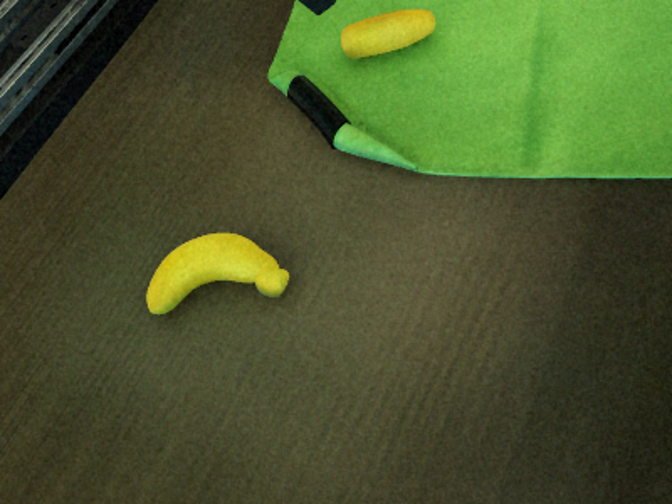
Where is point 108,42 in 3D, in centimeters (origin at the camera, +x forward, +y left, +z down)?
(49.8, 19.2, -17.6)

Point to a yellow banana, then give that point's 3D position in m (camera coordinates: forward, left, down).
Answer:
(182, 274), at (0.266, 0.070, 0.011)

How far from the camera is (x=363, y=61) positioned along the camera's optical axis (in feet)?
1.07

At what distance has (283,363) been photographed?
24.9cm

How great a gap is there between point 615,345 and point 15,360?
27.3 cm

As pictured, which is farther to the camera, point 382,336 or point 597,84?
point 597,84

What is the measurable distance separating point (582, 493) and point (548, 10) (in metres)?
0.23

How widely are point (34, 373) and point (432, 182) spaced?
213 mm

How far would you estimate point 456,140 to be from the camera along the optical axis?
282 mm

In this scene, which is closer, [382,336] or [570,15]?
[382,336]

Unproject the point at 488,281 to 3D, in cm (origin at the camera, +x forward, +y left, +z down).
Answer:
(24.3, -6.1, 1.2)

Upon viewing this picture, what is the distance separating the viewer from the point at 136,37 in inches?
16.04

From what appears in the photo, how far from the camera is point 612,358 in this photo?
0.21 m

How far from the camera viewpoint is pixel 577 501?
7.65 inches

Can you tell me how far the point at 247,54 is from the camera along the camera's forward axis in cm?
36.3

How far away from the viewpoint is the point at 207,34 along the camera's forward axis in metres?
0.39

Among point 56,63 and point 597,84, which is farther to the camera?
point 56,63

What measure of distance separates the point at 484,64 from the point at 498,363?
15.6 centimetres

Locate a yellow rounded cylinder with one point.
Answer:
[405, 31]
